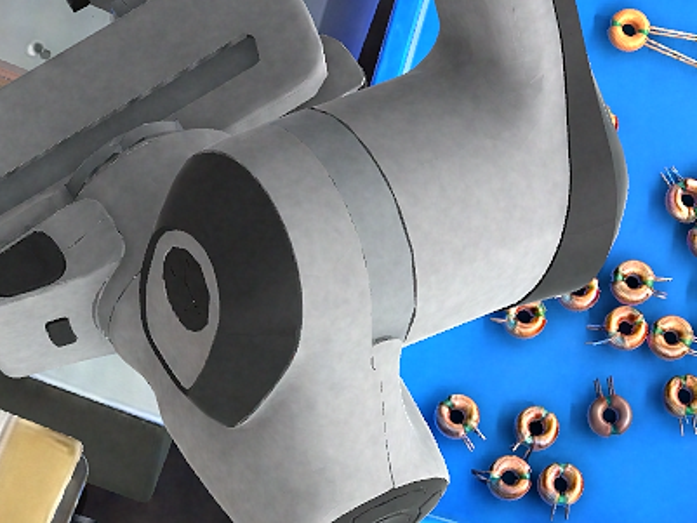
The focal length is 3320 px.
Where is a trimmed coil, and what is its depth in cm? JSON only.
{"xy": [685, 341], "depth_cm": 164.9}
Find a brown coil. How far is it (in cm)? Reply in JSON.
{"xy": [609, 430], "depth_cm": 163.9}
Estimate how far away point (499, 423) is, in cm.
165.1
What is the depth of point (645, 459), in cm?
164.9
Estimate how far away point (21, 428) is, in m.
1.61
